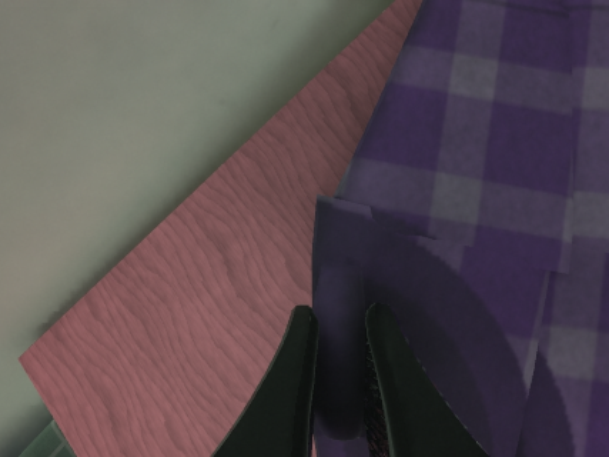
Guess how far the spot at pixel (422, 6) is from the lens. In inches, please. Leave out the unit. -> 6.3
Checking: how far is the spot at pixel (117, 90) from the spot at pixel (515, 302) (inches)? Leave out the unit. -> 5.5
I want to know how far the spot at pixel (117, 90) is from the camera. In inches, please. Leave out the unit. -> 6.4
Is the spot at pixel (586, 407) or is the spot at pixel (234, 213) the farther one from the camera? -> spot at pixel (234, 213)
